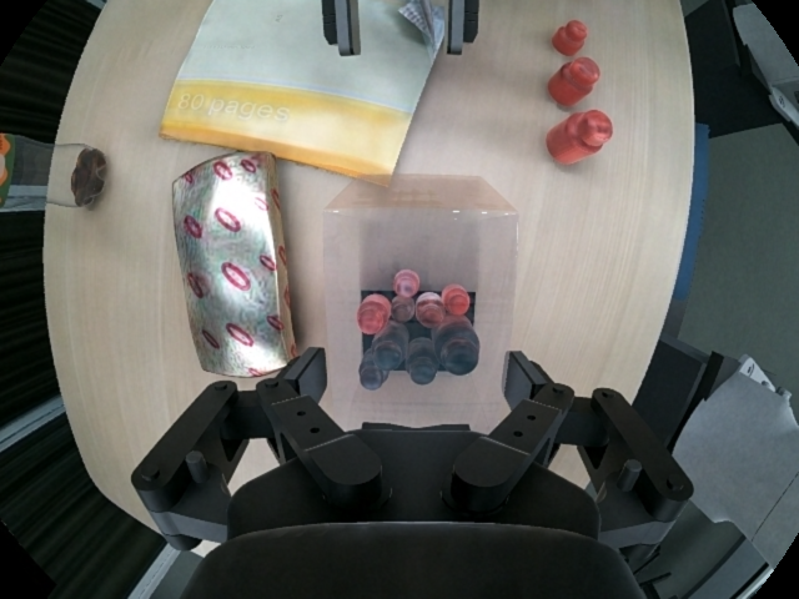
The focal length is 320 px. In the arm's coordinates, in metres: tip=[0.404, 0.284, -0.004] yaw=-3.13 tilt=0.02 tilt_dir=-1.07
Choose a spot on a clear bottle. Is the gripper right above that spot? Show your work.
Clear bottle: pixel (69, 162)
Going straight down, the gripper lands at: (415, 326)
Error right in the picture ≈ -0.299 m
Error up in the picture ≈ 0.145 m
Picture right, in the arm's axes = (cos(yaw), sin(yaw)) = (cos(-3.13), sin(-3.13)) = (-1.000, -0.012)
Picture up, in the arm's axes = (-sin(yaw), cos(yaw)) = (0.012, -1.000)
Move = error right × picture right + error up × picture up = -0.299 × (-1.000, -0.012) + 0.145 × (0.012, -1.000) = (0.301, -0.141) m
Target = tip + move = (0.404, 0.284) + (0.301, -0.141) = (0.705, 0.143) m
Length of the move = √(0.301² + (-0.141)²) = 0.332 m
Lined up (within 0.02 m)? 0.332 ≥ 0.02, so no
